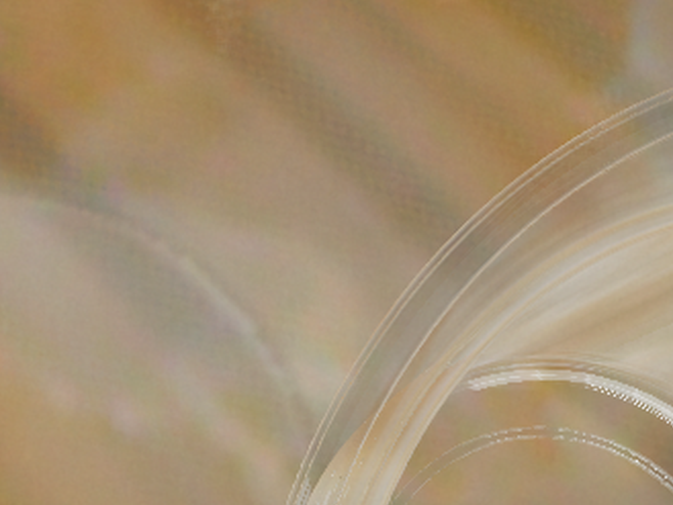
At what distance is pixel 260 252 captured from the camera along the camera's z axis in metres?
0.203

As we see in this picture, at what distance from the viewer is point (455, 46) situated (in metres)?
0.212

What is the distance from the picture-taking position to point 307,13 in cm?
21.2

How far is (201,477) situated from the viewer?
196mm

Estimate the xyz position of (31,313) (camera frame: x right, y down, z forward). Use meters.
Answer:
(-0.049, 0.010, 0.199)

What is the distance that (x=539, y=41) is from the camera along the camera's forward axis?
0.213m

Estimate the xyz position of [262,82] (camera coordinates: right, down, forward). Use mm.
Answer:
(-12, -29, 209)

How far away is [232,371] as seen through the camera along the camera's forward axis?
19.9cm

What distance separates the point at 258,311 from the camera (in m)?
0.201

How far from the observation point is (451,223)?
0.676ft

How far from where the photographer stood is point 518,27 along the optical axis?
0.701 ft

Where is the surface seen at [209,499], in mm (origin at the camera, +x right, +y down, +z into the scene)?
(-20, 38, 195)
